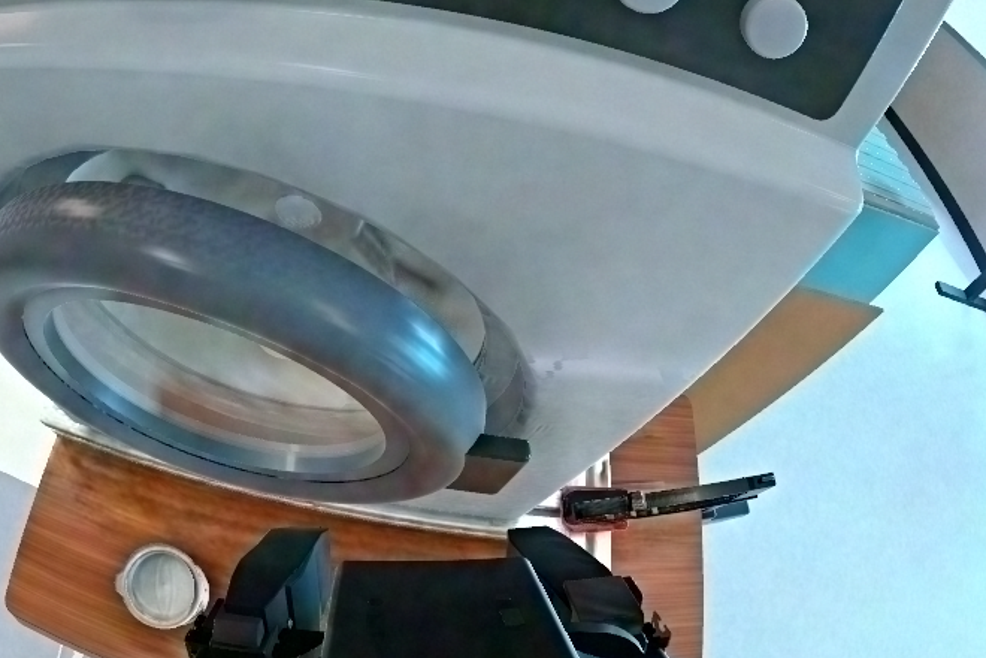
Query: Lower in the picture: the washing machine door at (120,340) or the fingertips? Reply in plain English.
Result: The fingertips are lower in the picture.
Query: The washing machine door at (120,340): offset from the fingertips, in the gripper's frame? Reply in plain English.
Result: The TCP reaches the washing machine door at (120,340) after a tool-frame translation of 13.0 centimeters left, 4.7 centimeters up and 7.5 centimeters forward.
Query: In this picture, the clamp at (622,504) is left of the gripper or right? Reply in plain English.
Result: For the clamp at (622,504), it's right.
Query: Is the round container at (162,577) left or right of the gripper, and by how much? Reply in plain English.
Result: Roughly 19.6 centimeters left for the round container at (162,577).
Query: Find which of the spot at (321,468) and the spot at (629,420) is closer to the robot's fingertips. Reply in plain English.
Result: I'd say the spot at (629,420).
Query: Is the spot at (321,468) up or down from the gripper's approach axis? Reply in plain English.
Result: For pointing at the spot at (321,468), the required vertical shift in the gripper's own frame is down.
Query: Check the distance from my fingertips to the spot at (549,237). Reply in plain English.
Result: It measures 9.5 centimeters.
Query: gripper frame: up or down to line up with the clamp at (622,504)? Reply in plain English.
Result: For pointing at the clamp at (622,504), the required vertical shift in gripper coordinates is down.
